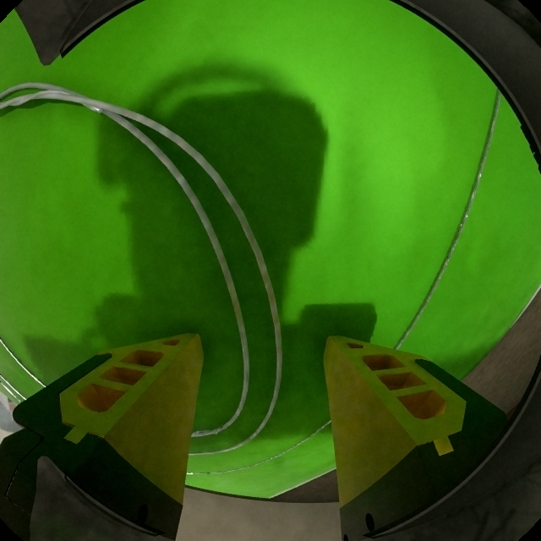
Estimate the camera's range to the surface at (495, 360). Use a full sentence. The estimated depth of the surface at (495, 360) from the camera is 0.958 m.
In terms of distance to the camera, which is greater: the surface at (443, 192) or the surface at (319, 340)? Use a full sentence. Seen from the camera, of the surface at (443, 192) and the surface at (319, 340) the further one is the surface at (319, 340).
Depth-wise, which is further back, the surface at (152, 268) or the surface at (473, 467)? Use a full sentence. Between the surface at (152, 268) and the surface at (473, 467), the one lying at greater depth is the surface at (152, 268).
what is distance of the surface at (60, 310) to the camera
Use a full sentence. Relative to the camera, the surface at (60, 310) sits at a depth of 0.090 m.
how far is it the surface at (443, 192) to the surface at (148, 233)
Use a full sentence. Measured in 3D, the distance from the surface at (443, 192) to the surface at (148, 233) is 0.102 m.
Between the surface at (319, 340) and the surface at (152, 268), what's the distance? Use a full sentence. The distance separating the surface at (319, 340) and the surface at (152, 268) is roughly 0.070 m.
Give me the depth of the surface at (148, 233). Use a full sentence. From the viewpoint of this photo, the surface at (148, 233) is 0.076 m away.
